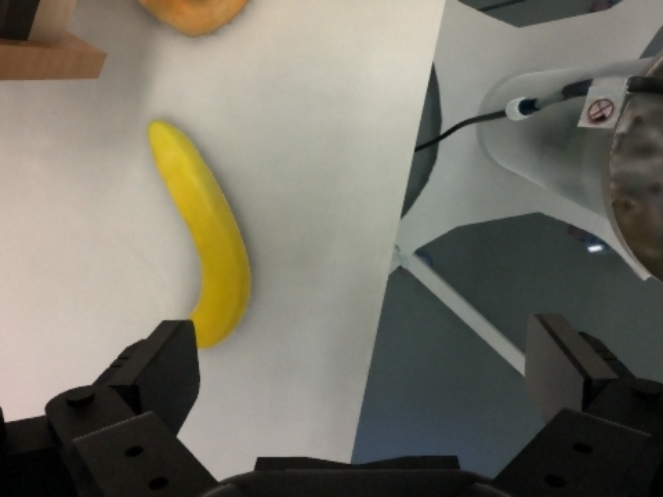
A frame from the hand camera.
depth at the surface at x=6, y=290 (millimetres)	495
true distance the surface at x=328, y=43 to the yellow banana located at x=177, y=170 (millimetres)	149
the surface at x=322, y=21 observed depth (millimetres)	426
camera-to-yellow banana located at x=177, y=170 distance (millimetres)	429
